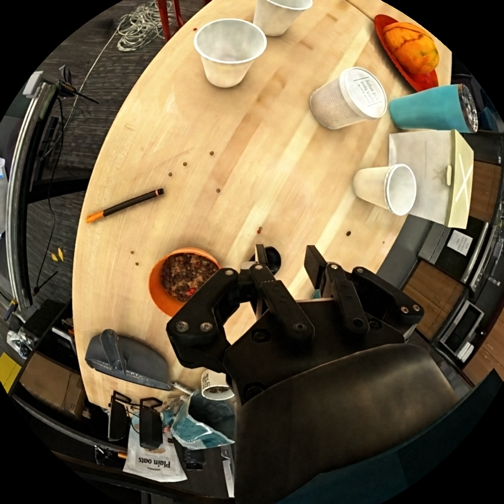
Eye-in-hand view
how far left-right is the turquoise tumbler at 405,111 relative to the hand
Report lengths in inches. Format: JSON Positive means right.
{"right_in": 10.5}

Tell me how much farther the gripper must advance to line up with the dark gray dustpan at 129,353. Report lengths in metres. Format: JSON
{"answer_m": 0.041}

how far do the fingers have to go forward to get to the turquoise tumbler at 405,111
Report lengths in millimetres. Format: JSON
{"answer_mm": 149}

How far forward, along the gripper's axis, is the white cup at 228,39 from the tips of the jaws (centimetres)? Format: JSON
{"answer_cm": 9.4}

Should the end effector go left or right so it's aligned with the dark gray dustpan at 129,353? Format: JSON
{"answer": "left"}

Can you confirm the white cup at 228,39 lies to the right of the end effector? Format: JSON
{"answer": false}

